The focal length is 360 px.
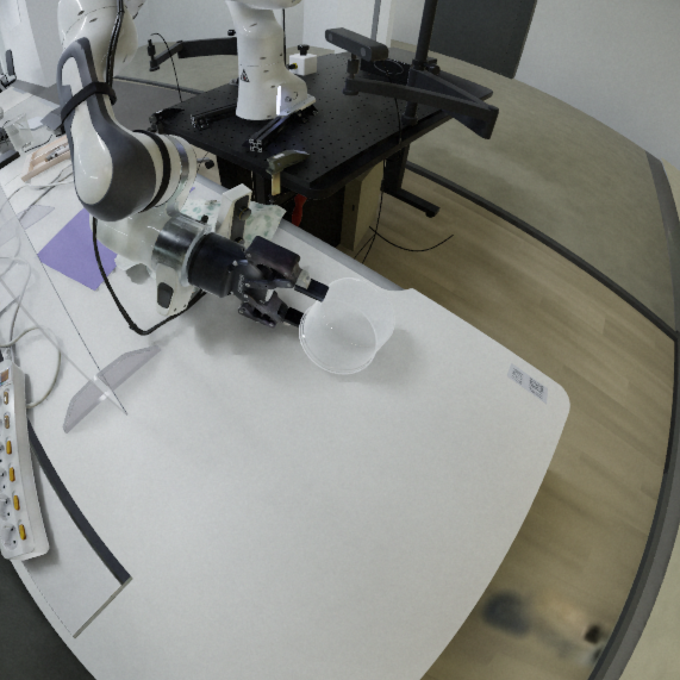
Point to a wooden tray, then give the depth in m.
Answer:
(37, 160), 0.783 m

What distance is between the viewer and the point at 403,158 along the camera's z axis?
1611mm

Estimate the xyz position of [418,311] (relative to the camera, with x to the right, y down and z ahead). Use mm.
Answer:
(124, -45, 549)

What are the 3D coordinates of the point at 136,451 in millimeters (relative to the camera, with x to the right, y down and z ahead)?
(-270, 150, 404)

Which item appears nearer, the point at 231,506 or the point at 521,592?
the point at 231,506

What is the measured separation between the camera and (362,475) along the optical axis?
1.359 feet

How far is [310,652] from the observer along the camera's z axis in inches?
11.61

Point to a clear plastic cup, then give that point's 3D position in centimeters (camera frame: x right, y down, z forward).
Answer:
[363, 323], at (2.8, -2.0, 42.4)

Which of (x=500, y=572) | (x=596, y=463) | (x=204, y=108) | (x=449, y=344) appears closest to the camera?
(x=449, y=344)

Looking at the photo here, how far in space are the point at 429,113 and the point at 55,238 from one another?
104.9 centimetres

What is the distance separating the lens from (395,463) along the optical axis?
16.68 inches

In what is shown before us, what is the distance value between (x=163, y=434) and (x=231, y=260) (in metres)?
0.24

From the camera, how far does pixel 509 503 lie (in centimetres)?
39.7

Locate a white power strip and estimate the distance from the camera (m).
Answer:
[1,467], 0.322 m

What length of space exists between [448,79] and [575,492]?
1.74 m

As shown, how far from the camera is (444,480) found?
0.41 meters

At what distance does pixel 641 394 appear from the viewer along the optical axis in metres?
1.28

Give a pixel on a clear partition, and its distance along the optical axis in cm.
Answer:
(92,390), 40.3 cm

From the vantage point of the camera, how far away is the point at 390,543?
371 mm

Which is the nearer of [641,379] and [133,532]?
[133,532]

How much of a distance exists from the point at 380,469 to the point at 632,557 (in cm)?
141.6
